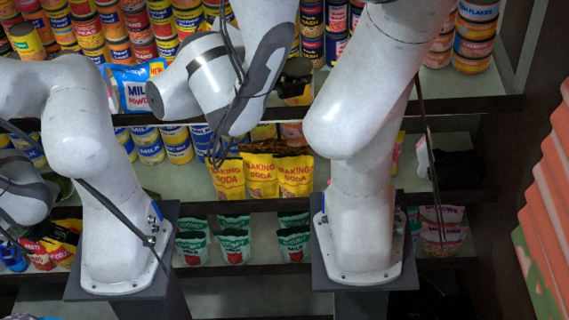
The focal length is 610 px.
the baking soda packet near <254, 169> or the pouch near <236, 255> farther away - The pouch
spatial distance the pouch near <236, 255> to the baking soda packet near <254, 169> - 1.2 feet
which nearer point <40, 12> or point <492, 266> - Point <40, 12>
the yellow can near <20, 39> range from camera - 4.1 feet
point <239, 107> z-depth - 3.1 feet
